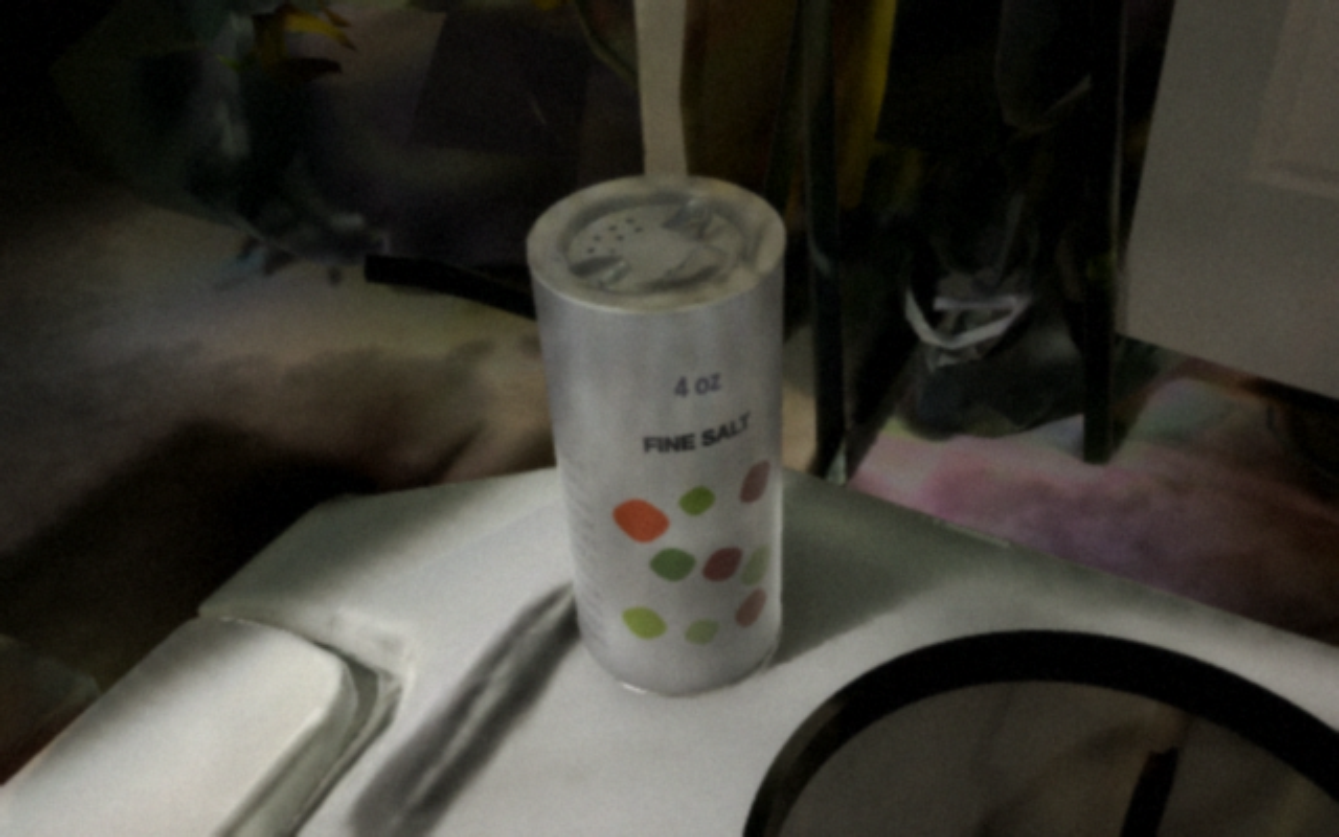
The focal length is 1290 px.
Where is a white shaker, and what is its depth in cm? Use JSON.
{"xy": [628, 409], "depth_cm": 19.8}
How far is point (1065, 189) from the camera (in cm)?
163.6
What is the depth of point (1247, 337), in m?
1.491
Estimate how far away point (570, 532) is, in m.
0.231
